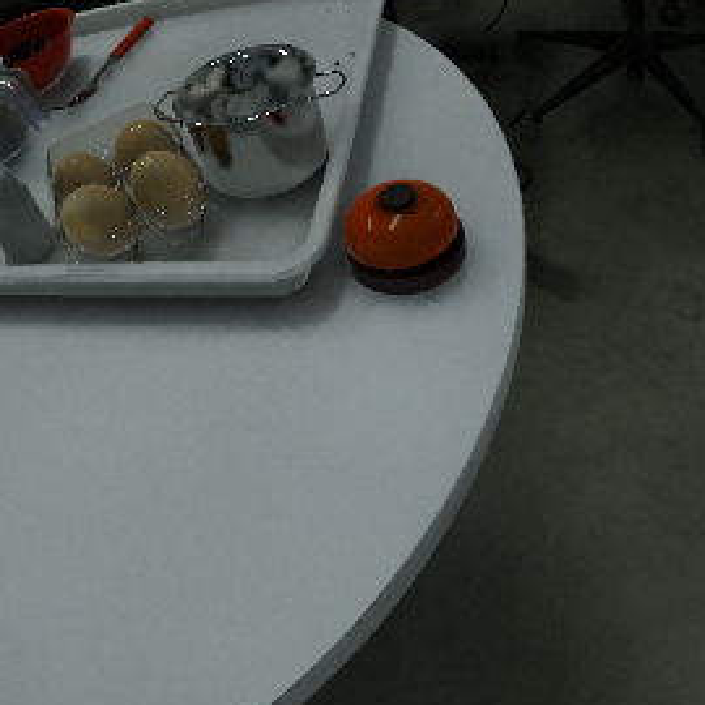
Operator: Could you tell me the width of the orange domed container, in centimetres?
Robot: 7.0
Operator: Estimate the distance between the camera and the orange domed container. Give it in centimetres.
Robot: 37.1
